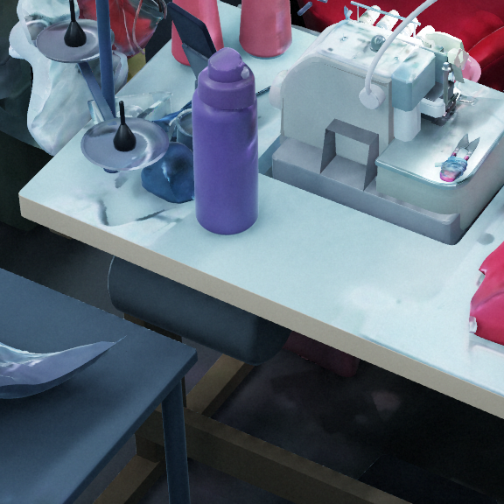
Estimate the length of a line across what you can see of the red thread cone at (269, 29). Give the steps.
Physical size ≈ 7.8 cm
Edge pixels: (239, 29), (291, 29)
Size in the image = 291 - 239 = 52 px
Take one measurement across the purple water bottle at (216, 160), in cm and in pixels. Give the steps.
Physical size ≈ 9.1 cm
Edge pixels: (193, 161), (258, 160)
Size in the image = sqrt((258 - 193)^2 + (161 - 160)^2) = 65 px
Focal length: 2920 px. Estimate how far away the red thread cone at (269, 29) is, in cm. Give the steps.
Distance = focal length * physical size / size in the image = 2920 * 7.8 / 52 = 438.0 cm
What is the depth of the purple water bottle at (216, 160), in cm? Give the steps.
Distance = focal length * physical size / size in the image = 2920 * 9.1 / 65 = 408.8 cm
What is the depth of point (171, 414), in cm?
427.0
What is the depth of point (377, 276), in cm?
413.1
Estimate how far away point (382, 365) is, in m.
4.051
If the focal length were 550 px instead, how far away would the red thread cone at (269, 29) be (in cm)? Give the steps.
Distance = focal length * physical size / size in the image = 550 * 7.8 / 52 = 82.5 cm
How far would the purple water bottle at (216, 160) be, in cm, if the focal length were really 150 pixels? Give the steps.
Distance = focal length * physical size / size in the image = 150 * 9.1 / 65 = 21.0 cm
